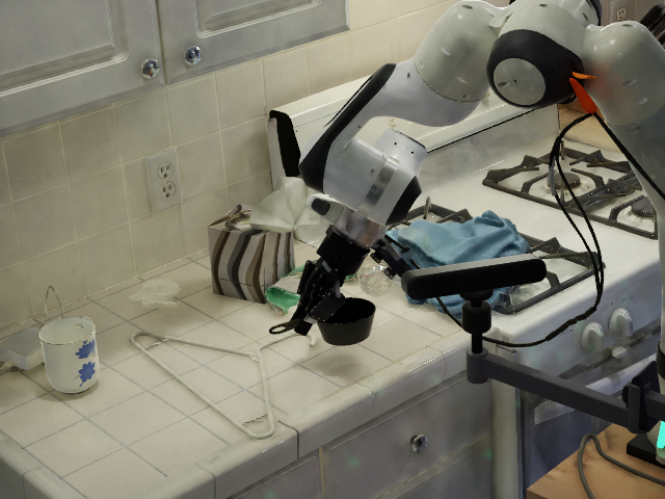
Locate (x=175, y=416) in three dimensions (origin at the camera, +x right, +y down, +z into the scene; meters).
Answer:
(-0.241, 0.255, 2.121)

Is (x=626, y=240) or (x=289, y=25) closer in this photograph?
(x=289, y=25)

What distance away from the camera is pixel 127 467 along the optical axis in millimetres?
2003

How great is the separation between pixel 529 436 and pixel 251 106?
31.96 inches

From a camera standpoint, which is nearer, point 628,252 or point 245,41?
point 245,41

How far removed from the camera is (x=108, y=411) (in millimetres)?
2146

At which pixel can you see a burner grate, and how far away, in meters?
(549, 244), 2.552 meters

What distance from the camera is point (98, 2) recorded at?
6.551 ft

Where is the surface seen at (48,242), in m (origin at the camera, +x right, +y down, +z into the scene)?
(-0.496, -0.012, 2.422)

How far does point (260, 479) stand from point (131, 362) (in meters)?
0.351

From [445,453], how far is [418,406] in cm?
13.2

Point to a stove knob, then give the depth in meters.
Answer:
(622, 331), 2.438 meters

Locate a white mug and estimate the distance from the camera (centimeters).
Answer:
(73,347), 214.7 centimeters

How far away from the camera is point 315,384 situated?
218.2cm

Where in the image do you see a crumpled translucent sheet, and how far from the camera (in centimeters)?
[157,288], 247.9 centimeters

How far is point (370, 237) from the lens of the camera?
83.99 inches

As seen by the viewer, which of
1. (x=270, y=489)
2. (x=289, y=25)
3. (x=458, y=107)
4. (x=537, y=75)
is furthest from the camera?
(x=289, y=25)

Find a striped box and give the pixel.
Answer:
(231,236)

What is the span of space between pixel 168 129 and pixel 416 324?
588mm

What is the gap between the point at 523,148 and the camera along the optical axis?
303.6cm

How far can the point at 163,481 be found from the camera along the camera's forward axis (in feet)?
6.445

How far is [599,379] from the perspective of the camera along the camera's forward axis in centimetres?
246.2
